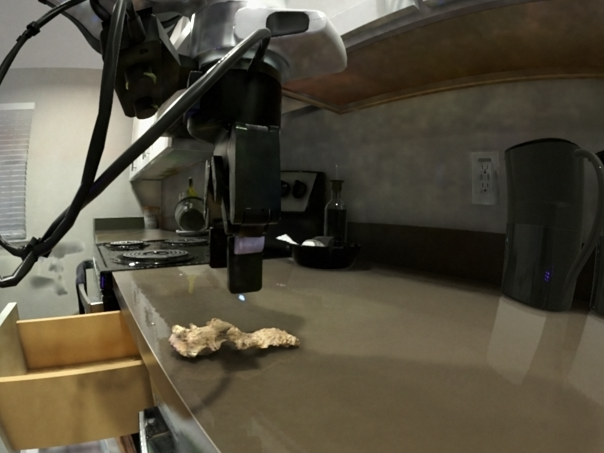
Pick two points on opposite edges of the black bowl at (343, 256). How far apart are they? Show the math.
Physical size ≈ 14.9 cm
Edges: (291, 254), (357, 255)
Size in pixels = sqrt((357 - 291)^2 + (255 - 254)^2) = 66 px
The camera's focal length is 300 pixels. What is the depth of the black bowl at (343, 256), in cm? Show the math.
Depth = focal length * physical size / size in pixels = 300 * 14.9 / 66 = 67.7 cm
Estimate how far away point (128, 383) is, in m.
0.333
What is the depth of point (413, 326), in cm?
30.1
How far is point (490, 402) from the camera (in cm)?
14.8
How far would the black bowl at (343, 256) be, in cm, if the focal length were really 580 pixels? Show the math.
Depth = focal length * physical size / size in pixels = 580 * 14.9 / 66 = 130.9 cm
